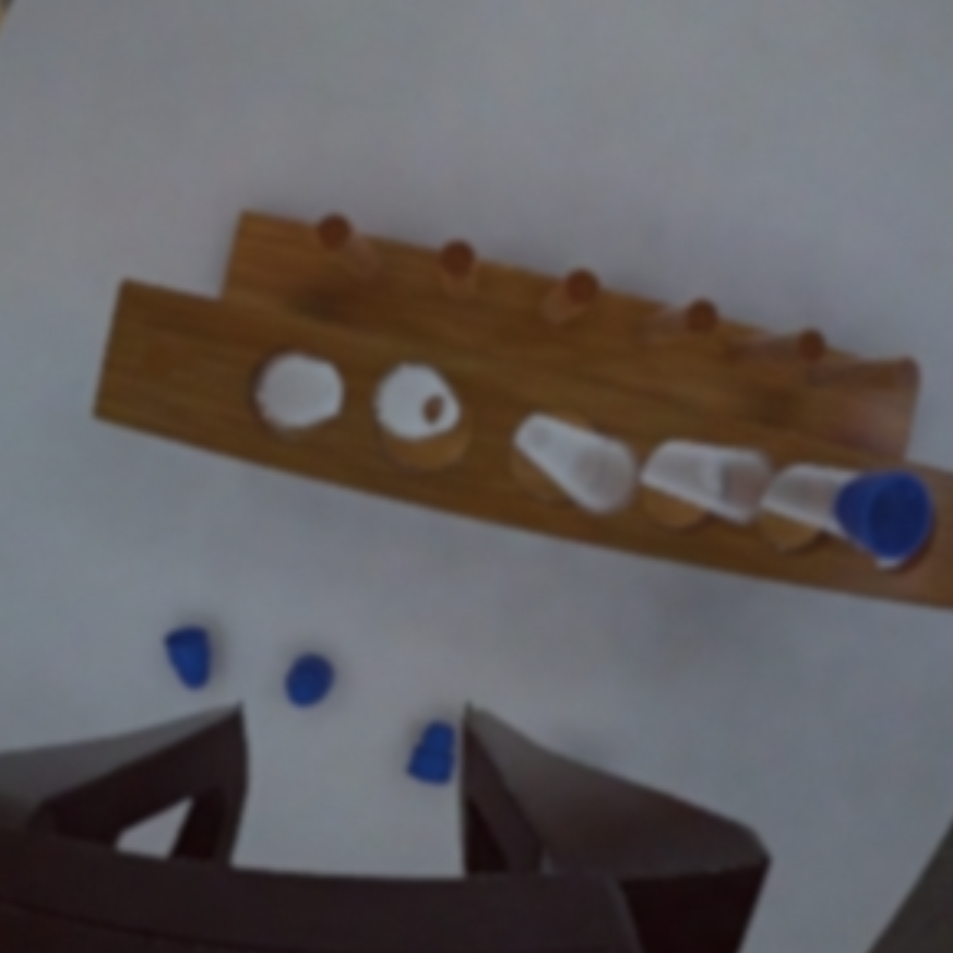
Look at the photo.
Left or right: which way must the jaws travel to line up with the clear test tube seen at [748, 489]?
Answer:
right
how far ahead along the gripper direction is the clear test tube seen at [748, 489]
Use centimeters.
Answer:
about 2.3 cm
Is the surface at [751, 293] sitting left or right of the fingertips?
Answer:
right
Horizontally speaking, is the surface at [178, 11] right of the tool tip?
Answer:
no
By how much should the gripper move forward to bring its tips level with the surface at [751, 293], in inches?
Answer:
about 4.7 in
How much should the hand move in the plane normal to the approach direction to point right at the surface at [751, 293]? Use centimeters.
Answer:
12.5 cm right / 8.4 cm up
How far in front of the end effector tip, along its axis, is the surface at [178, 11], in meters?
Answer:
about 0.144 m
